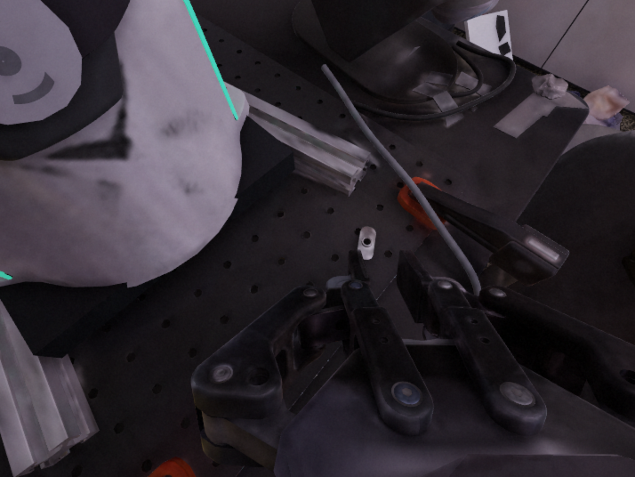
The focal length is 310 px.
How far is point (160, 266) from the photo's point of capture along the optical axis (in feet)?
0.540

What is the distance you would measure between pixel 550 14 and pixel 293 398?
1.893 m

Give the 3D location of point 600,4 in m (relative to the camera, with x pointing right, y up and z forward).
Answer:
(1.125, 0.928, 1.226)

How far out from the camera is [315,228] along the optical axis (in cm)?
21.8

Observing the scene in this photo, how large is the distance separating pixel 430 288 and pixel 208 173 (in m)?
0.121

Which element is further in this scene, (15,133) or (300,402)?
(300,402)

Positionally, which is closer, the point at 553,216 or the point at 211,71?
the point at 211,71

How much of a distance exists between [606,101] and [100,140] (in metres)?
1.795

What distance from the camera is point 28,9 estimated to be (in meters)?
0.073

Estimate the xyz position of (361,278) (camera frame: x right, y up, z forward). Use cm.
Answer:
(1.9, -1.8, 13.6)

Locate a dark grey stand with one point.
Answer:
(353, 24)

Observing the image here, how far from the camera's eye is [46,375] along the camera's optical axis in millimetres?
161

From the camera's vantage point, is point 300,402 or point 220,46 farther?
point 220,46

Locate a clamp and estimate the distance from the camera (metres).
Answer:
(530,261), 0.174 metres

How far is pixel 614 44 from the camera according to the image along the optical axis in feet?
4.196

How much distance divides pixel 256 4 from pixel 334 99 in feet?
0.596

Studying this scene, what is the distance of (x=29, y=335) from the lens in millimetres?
152

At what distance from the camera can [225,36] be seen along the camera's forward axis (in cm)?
30.5

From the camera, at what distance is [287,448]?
2.64 inches
